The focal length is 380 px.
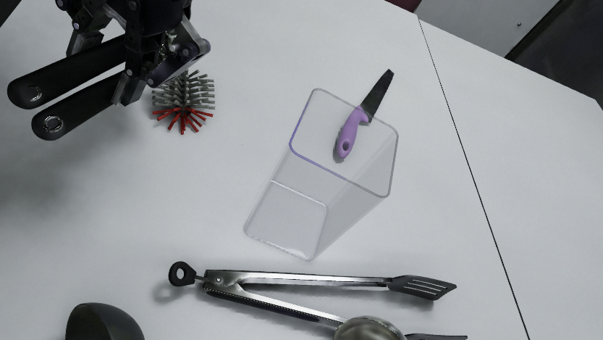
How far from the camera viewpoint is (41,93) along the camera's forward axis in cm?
30.4

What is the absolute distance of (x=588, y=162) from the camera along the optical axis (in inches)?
37.89

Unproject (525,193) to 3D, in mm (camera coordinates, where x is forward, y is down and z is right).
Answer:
(753, 49, 457)

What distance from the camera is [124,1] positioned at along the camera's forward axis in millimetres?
301

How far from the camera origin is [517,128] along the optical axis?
904mm

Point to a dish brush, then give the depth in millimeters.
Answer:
(182, 89), 519 millimeters

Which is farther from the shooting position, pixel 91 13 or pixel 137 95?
pixel 137 95

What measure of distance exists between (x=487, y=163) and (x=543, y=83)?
0.594 m

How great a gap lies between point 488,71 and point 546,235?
518 mm

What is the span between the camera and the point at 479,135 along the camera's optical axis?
81.2cm

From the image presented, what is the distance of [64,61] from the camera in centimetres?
32.5

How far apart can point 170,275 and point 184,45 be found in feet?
0.683

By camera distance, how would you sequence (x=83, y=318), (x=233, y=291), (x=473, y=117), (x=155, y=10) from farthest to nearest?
(x=473, y=117), (x=233, y=291), (x=83, y=318), (x=155, y=10)

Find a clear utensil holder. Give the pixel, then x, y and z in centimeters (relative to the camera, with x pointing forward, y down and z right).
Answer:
[329,156], at (46.4, -1.6, 3.4)

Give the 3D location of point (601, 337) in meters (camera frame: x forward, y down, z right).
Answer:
(0.597, 0.275, 0.494)

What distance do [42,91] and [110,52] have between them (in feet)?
0.229

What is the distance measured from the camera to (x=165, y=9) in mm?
293

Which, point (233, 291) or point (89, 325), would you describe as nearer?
point (89, 325)

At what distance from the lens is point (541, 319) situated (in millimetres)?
567
